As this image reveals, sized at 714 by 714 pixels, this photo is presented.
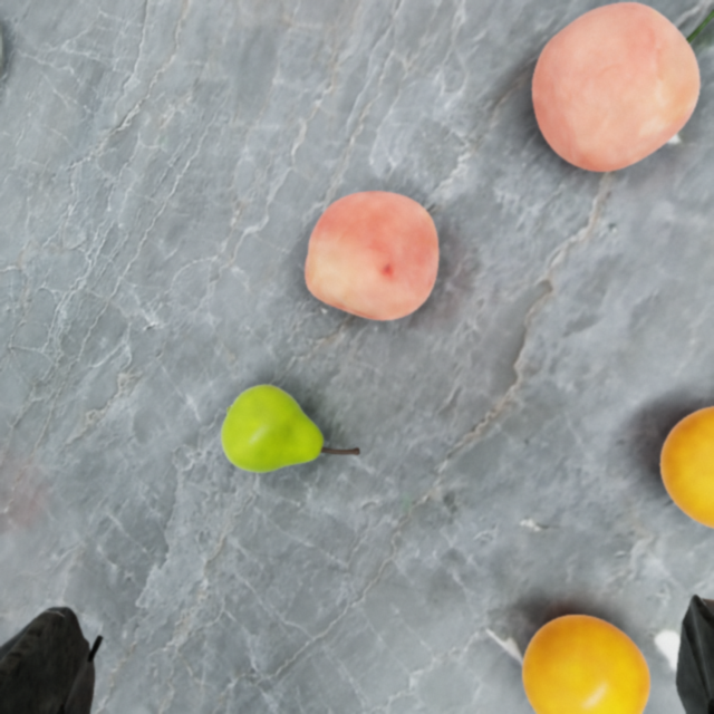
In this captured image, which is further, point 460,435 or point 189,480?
point 189,480

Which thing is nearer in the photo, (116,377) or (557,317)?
(557,317)

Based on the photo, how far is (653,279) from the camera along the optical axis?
207 millimetres

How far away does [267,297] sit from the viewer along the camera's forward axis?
0.263 metres

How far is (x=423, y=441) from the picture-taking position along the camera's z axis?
23.5 cm

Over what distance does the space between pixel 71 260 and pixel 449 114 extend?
6.95 inches

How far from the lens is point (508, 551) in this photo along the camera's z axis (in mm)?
222

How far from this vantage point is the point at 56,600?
0.993 ft

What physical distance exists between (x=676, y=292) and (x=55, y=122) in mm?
269

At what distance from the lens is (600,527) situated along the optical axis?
21.0cm

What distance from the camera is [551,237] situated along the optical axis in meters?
0.219

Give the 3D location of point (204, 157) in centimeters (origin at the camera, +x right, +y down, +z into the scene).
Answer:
(-6.1, -8.0, 27.8)

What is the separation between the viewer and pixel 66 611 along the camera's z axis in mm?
97

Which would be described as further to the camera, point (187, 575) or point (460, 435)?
point (187, 575)

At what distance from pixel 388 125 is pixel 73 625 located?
0.195 m

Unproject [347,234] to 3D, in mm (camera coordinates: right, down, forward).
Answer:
(-3, -36, 207)

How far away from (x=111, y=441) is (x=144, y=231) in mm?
89
